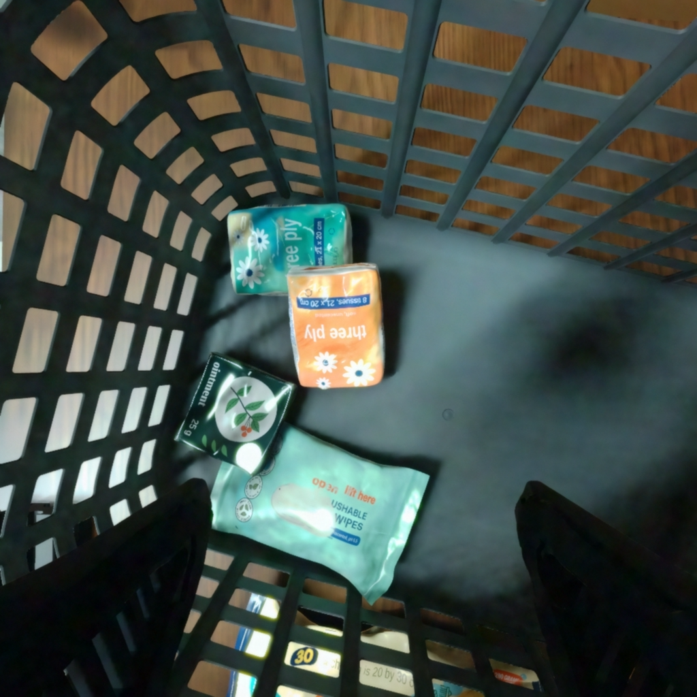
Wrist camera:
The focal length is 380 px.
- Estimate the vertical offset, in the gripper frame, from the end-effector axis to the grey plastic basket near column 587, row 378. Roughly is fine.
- 5 cm down
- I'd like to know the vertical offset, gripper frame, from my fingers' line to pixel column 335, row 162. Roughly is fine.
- 8 cm up
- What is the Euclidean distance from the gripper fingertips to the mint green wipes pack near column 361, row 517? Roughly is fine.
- 15 cm
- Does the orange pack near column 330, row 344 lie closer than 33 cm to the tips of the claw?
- Yes
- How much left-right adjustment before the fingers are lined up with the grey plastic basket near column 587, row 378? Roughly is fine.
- 15 cm right
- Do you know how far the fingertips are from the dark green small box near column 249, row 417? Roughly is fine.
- 16 cm
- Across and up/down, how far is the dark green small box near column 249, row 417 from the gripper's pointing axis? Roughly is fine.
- 7 cm left / 6 cm down
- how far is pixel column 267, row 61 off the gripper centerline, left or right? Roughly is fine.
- 7 cm left
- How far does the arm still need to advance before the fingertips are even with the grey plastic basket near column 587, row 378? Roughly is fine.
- 16 cm
